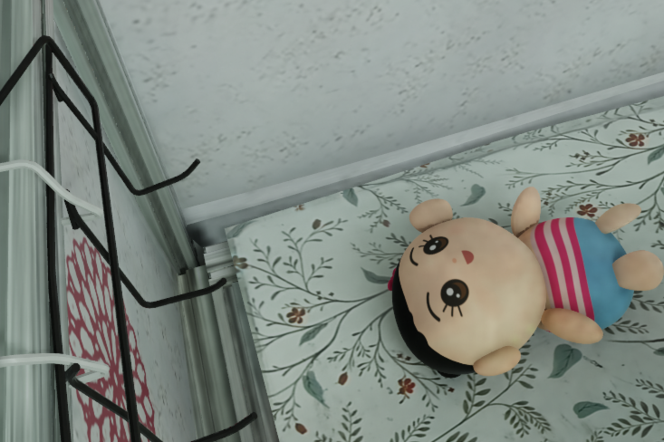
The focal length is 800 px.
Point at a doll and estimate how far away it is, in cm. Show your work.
Position in the image: (471, 279)
Endpoints: (392, 296), (661, 262)
Apparent size = sqrt((661 - 392)**2 + (296 - 262)**2) = 271 px
True size ~ 18.1 cm
Distance = focal length * true size / apparent size = 800 * 18.1 / 271 = 53.4 cm
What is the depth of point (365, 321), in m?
0.647
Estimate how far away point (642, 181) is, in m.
0.685
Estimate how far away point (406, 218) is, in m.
0.705
